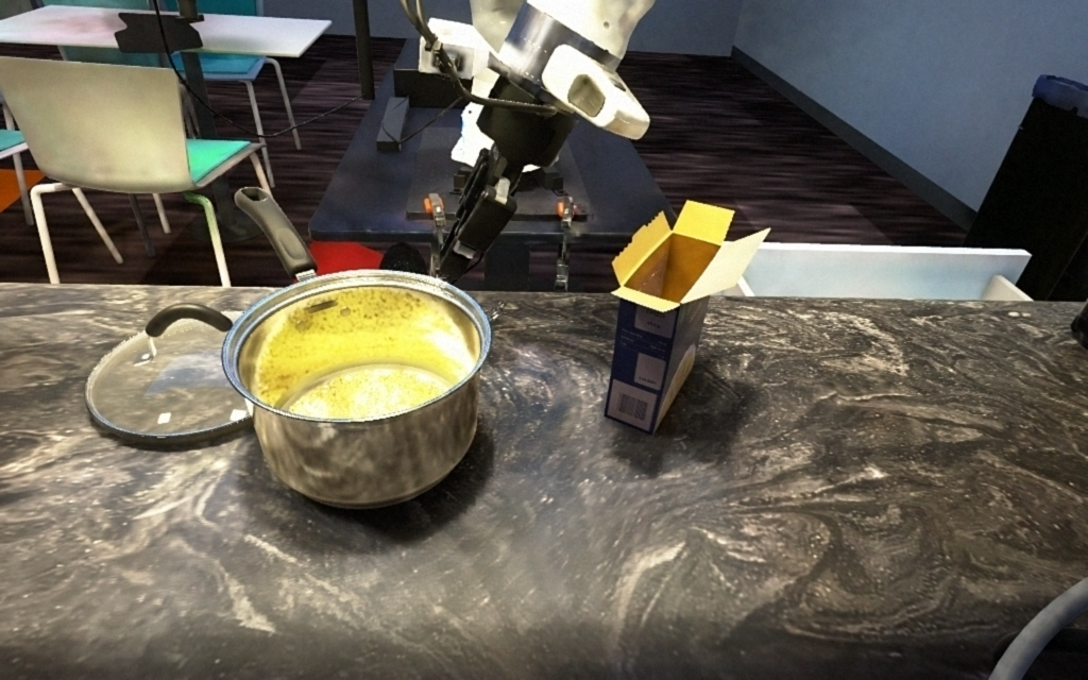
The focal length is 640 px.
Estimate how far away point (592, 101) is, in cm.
47.1
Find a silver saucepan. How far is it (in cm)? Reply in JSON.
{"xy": [334, 453], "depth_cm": 39.6}
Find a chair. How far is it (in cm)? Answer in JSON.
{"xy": [118, 119], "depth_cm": 167.1}
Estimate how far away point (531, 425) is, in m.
0.52
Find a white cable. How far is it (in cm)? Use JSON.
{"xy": [1018, 657], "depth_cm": 20.2}
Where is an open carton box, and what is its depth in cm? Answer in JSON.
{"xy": [683, 279], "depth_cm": 56.2}
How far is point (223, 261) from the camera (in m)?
1.87
